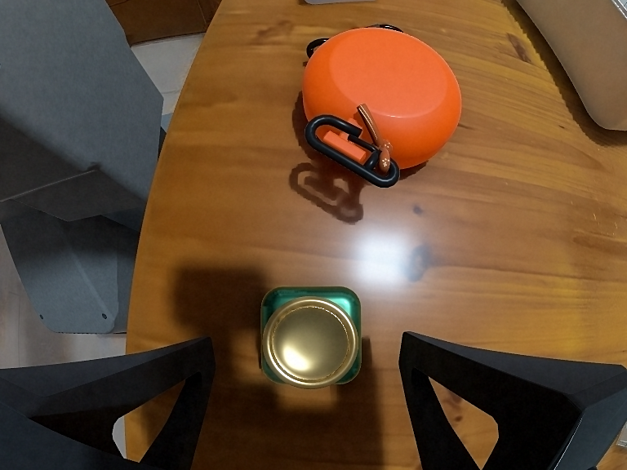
The orange round case seen at [384, 86] and the green jar seen at [329, 323] are 9.8 cm apart.
From where the picture was taken, the orange round case seen at [384, 86] is about 11.8 cm away.
Of the point at [339, 223] and the green jar seen at [329, 323], the one with the larger depth is the point at [339, 223].
As the crow flies, the point at [431, 301] to the point at [349, 427] is 7.2 cm.
The distance from the camera to the point at [106, 430] comes out to 4.1 cm.
